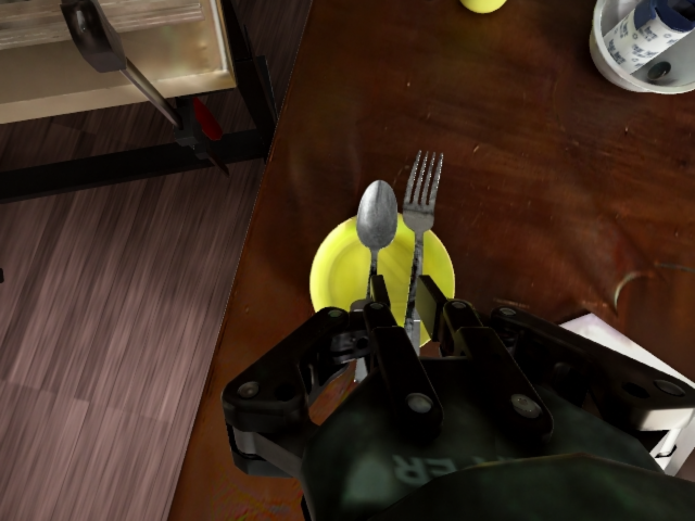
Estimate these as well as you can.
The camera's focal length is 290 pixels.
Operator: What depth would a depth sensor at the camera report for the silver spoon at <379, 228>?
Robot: roughly 23.9 cm
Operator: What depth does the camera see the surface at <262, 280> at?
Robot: roughly 27.8 cm
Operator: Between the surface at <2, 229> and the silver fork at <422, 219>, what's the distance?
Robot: roughly 148.6 cm
